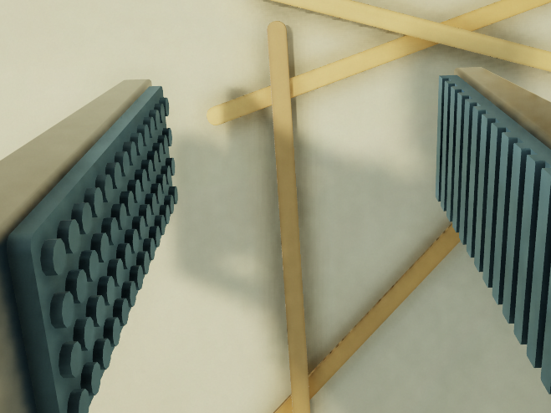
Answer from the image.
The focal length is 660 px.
Quick one: in the hand's frame, is the wooden stirrer at pixel column 346, row 347 up or down from the tool line, and how far?
Down by 7.2 centimetres.
Teleop check — nudging the hand 11 centimetres forward, would it still be short of the wooden stirrer at pixel column 346, row 347? True or false?
False.
Looking at the image, does the wooden stirrer at pixel column 346, row 347 sit to the right of the end effector? True or false?
True.
